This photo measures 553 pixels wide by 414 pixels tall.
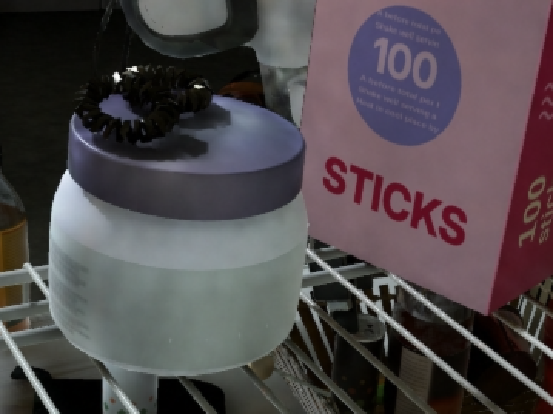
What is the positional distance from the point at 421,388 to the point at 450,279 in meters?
0.365

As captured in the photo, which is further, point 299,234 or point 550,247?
point 550,247

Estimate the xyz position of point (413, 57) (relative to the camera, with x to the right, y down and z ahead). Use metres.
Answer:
(0.060, -0.065, 0.450)

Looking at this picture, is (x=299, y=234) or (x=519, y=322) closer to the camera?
(x=299, y=234)

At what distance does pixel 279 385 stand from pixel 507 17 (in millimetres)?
590

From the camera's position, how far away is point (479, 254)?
452 millimetres

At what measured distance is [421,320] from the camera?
0.792m

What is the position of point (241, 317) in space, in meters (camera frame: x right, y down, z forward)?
(-0.013, 0.041, 0.389)

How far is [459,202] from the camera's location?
1.484 feet

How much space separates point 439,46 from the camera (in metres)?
0.440

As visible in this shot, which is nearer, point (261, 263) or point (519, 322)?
point (261, 263)

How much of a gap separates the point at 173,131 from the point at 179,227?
4.3 centimetres

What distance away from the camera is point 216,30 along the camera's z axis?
0.729m

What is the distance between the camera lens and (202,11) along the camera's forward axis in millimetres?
727

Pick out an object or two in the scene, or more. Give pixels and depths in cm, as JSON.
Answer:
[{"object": "sweetener box", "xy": [462, 150], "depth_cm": 44.5}, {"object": "white jar", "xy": [144, 291], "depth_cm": 37.6}]

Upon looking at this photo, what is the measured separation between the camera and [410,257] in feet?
1.569

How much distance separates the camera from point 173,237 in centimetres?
37.0

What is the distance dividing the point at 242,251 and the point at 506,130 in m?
0.128
